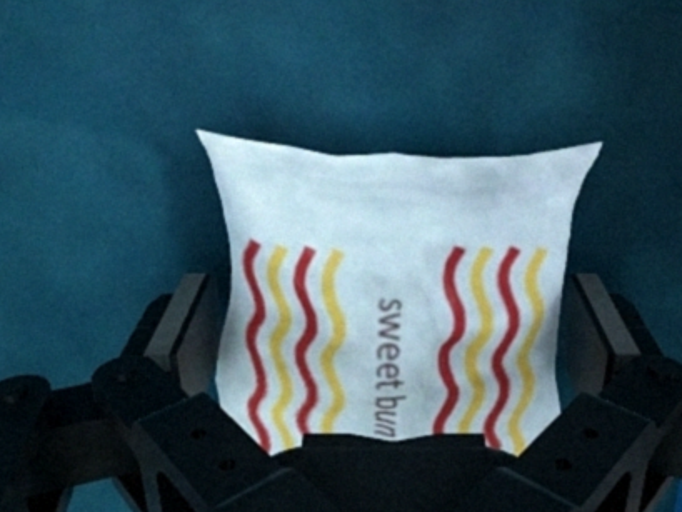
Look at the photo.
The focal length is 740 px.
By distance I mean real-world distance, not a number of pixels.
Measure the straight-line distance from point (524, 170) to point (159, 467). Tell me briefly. Looks like 9.3cm.
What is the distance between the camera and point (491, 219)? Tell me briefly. The camera is 15.8cm from point (491, 219).
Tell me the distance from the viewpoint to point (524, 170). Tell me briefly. Depth: 15.6cm.
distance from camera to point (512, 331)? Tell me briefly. I'd estimate 16.2cm.
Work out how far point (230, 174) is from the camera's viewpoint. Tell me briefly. The camera is 16.2cm from point (230, 174).
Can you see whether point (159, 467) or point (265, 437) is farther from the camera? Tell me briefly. Point (265, 437).
